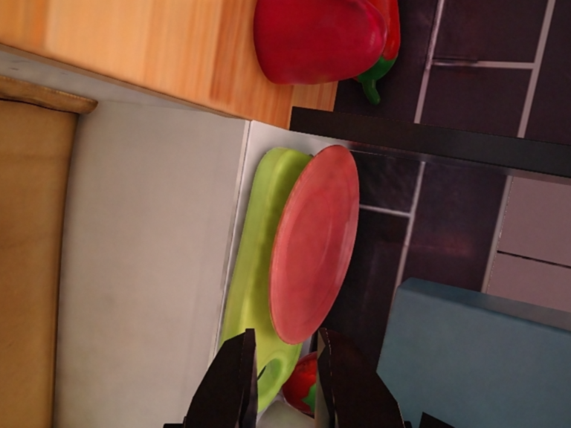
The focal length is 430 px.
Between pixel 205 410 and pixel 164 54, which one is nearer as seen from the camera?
pixel 205 410

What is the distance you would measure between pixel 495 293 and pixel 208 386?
3.992 feet

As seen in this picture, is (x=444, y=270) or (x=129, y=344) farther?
(x=444, y=270)

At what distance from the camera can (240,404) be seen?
4.25 inches

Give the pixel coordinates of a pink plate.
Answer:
(315, 238)

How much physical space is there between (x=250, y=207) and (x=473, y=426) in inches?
5.87

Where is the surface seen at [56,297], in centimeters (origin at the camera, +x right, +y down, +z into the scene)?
(-12.1, 4.4, 22.7)

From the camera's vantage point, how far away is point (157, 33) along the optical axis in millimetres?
123

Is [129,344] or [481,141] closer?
[481,141]

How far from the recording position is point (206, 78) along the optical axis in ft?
0.478

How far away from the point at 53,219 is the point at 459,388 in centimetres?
21.8

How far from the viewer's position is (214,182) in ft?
0.591

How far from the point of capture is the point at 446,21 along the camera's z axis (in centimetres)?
21.3

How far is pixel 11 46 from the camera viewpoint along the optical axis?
9.1cm

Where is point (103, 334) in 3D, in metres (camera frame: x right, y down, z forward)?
(-0.090, 0.060, 0.214)

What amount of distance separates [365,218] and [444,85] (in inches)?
3.61

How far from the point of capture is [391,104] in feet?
0.744

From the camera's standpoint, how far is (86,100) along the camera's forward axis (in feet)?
0.673
